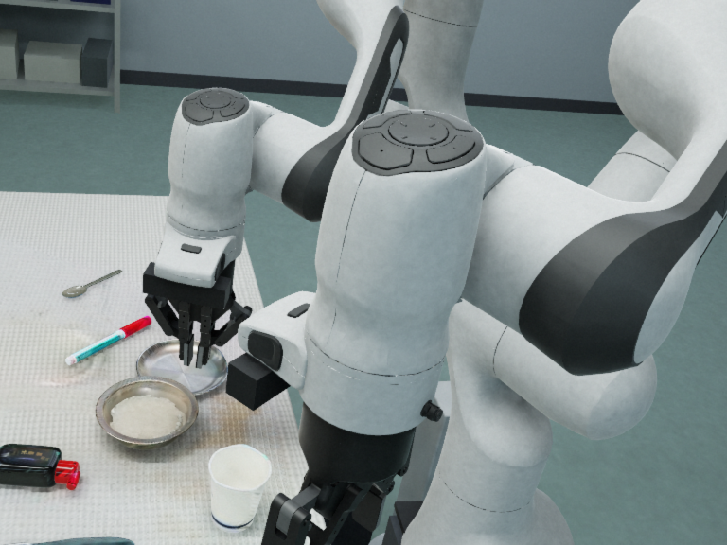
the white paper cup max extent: 10.3 centimetres
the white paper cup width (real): 6.2 centimetres
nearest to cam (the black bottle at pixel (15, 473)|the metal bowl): the black bottle
